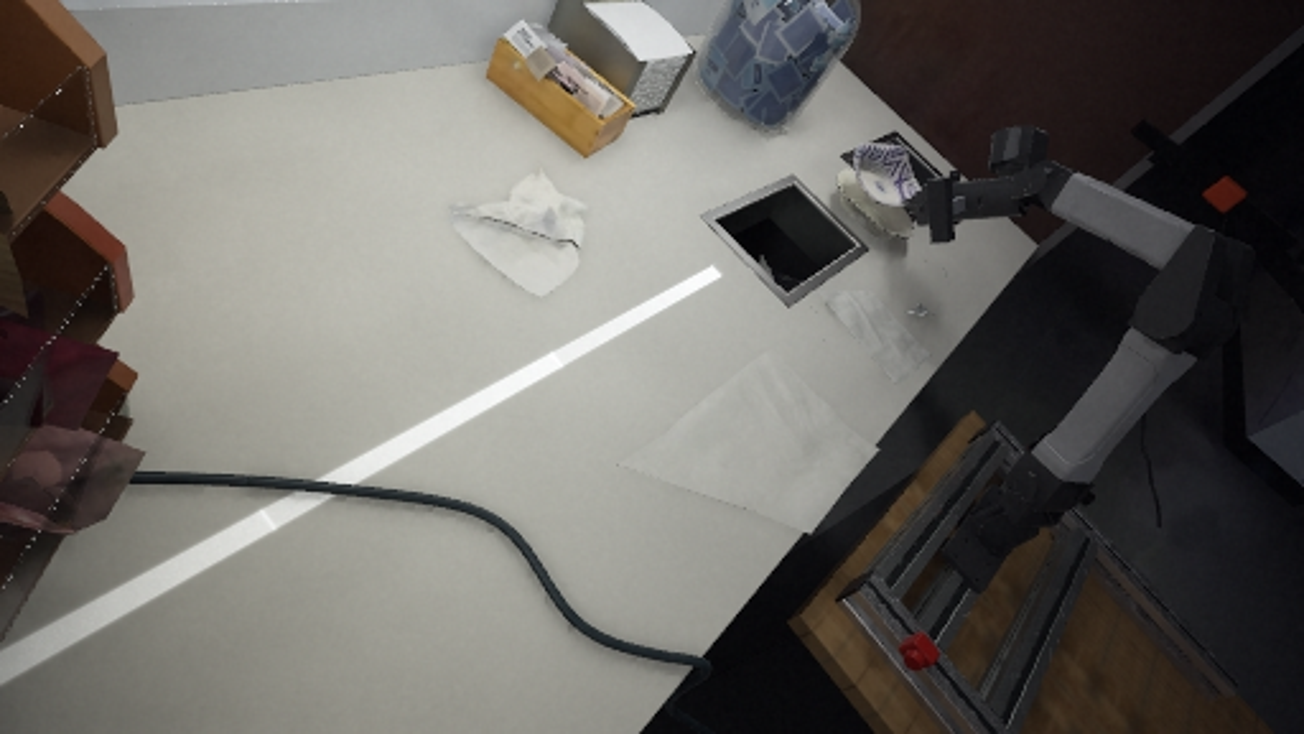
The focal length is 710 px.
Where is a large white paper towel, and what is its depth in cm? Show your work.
Position in the image: (747, 442)
Opposite edges: (695, 407), (817, 523)
Size in pixels = sqrt((817 - 695)^2 + (523 - 407)^2) = 168 px
True size ≈ 18.2 cm
Depth = focal length * true size / size in pixels = 710 * 18.2 / 168 = 76.9 cm
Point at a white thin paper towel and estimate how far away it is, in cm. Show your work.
Position in the image: (890, 355)
Opposite edges: (838, 290), (915, 371)
Size in pixels = sqrt((915 - 838)^2 + (371 - 290)^2) = 112 px
True size ≈ 16.2 cm
Depth = focal length * true size / size in pixels = 710 * 16.2 / 112 = 102.7 cm
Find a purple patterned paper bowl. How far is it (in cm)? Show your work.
Position in the image: (895, 174)
Opposite edges: (873, 143), (897, 206)
Size in pixels = sqrt((897 - 873)^2 + (206 - 143)^2) = 67 px
True size ≈ 11.5 cm
Depth = focal length * true size / size in pixels = 710 * 11.5 / 67 = 121.9 cm
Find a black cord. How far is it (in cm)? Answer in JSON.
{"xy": [375, 495], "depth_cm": 57.1}
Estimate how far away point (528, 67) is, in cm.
93.4
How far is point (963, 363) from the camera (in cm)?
280.9
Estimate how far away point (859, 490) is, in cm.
211.3
